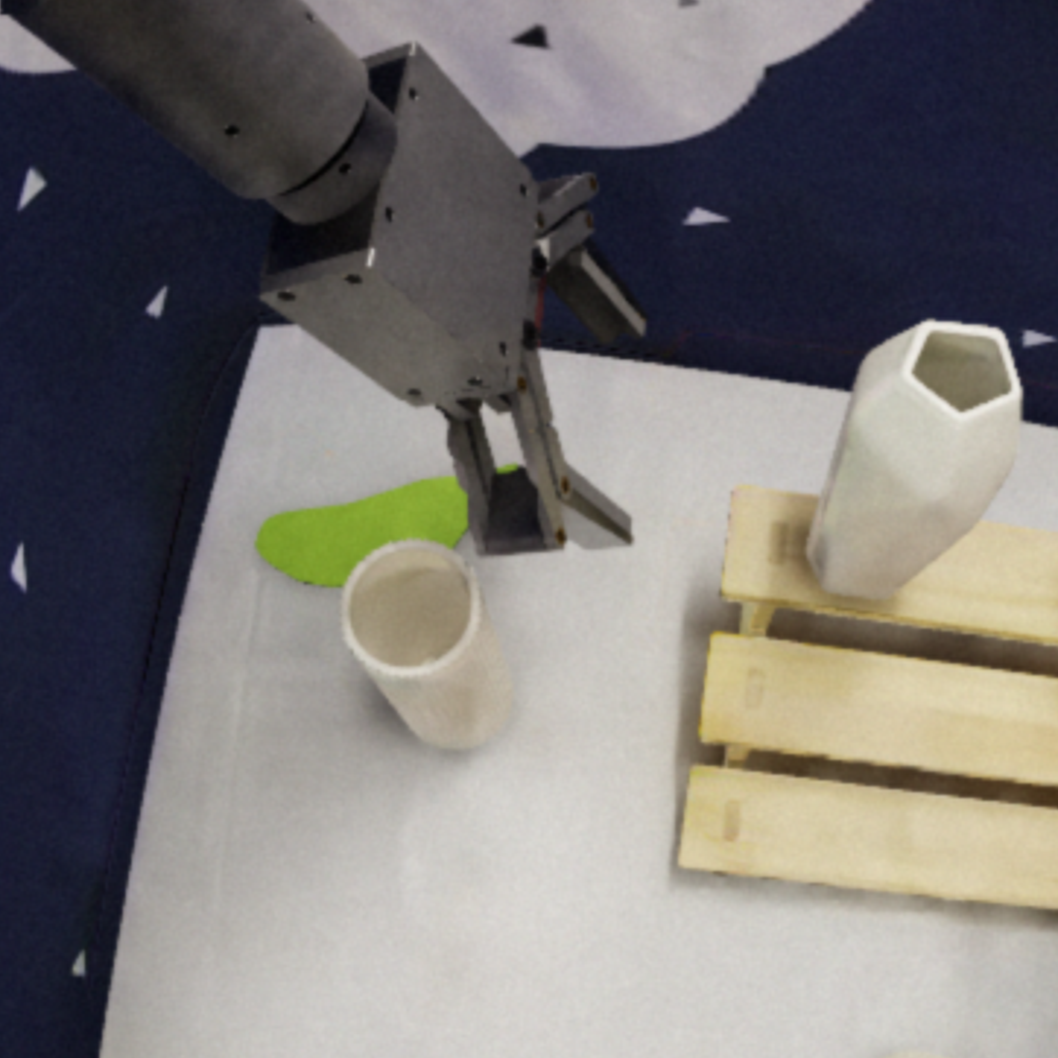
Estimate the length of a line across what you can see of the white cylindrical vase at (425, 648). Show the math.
Physical size: about 7.2 cm
Endpoints: (371, 675), (490, 616)
Size in pixels = sqrt((490 - 371)^2 + (675 - 616)^2) = 133 px
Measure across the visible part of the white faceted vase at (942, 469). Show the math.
Physical size: about 7.4 cm
Endpoints: (839, 438), (1002, 487)
Size in pixels = sqrt((1002 - 839)^2 + (487 - 438)^2) = 170 px
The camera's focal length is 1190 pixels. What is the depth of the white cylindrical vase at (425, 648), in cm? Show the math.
Distance from the camera = focal length * physical size / size in pixels = 1190 * 7.2 / 133 = 64.4 cm
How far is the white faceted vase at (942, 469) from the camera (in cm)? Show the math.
Distance from the camera = focal length * physical size / size in pixels = 1190 * 7.4 / 170 = 51.8 cm
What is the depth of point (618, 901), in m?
0.78
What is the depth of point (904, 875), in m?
0.73
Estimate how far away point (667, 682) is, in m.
0.81
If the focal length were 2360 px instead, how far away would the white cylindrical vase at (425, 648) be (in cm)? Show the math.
Distance from the camera = focal length * physical size / size in pixels = 2360 * 7.2 / 133 = 127.8 cm
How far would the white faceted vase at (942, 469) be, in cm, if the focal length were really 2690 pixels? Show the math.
Distance from the camera = focal length * physical size / size in pixels = 2690 * 7.4 / 170 = 117.1 cm
